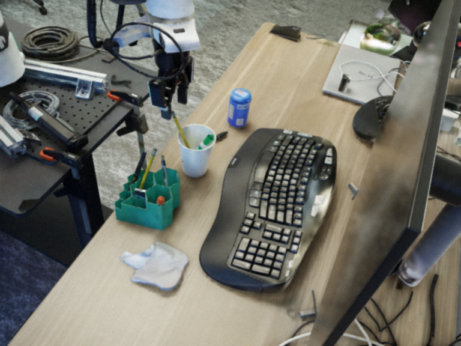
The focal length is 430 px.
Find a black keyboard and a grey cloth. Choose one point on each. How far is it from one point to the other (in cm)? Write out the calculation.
Black keyboard: pixel (241, 236), depth ≈ 91.0 cm
Grey cloth: pixel (149, 264), depth ≈ 87.2 cm
Difference across the image ≈ 19.3 cm
Depth difference = 91.0 - 87.2 = 3.8 cm
Distance = sqrt(difference across the image^2 + depth difference^2) = sqrt(19.3^2 + 3.8^2) = 19.7 cm
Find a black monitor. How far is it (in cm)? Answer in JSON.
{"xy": [372, 254], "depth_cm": 45.6}
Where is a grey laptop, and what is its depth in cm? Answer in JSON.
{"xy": [331, 84], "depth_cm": 134.8}
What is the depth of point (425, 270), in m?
0.847
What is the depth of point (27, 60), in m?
1.205
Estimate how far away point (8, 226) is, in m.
1.718
